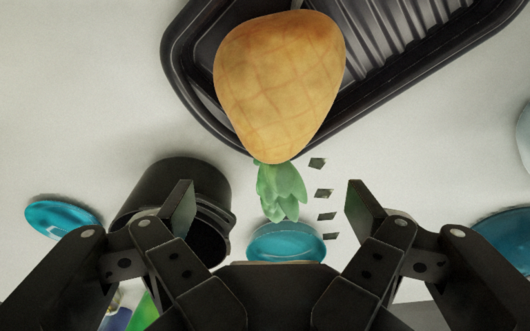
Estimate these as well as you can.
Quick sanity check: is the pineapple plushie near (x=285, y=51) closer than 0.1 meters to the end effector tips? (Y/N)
Y
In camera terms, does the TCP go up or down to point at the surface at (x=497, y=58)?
up
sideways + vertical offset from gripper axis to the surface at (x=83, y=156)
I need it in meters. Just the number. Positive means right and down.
(-0.208, 0.033)
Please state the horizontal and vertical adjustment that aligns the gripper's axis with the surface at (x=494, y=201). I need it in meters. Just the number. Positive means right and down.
(0.296, 0.103)
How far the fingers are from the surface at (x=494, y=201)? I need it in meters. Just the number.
0.347
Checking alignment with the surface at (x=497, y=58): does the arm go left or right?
right
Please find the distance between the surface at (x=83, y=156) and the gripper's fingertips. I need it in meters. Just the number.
0.248
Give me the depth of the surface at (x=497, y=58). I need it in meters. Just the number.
0.219
